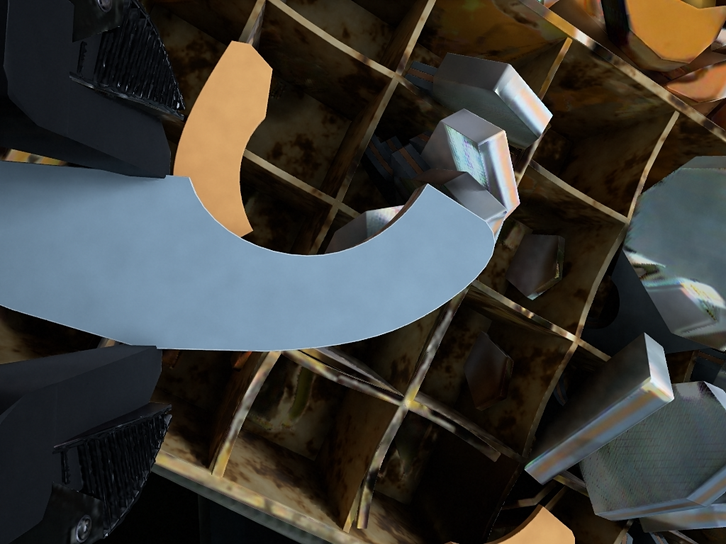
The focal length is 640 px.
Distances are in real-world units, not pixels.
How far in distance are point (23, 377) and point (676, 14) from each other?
1.370 ft

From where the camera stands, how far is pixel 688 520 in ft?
1.081

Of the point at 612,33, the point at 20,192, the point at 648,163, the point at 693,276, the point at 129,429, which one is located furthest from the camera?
the point at 612,33

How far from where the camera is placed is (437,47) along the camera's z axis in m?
0.419

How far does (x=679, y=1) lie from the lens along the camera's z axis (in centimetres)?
40.0

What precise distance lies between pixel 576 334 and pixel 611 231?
6.2 centimetres

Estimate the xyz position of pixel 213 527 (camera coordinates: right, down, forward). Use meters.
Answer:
(-0.120, 0.206, 0.518)

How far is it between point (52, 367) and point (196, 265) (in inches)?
2.18

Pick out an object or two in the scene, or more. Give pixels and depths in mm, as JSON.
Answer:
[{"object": "dark brown pentagonal slab", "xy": [532, 278], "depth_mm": 404}]

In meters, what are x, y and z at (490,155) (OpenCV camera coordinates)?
(0.048, -0.044, 0.244)

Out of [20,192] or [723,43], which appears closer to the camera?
[20,192]

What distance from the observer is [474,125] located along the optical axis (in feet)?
0.827

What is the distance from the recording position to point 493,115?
0.288 metres

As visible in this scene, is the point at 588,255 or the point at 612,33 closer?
the point at 588,255

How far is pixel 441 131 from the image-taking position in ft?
0.890

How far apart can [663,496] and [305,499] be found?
17.4 centimetres

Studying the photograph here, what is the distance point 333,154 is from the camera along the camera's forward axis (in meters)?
0.417

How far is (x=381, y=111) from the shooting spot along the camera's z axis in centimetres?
31.8
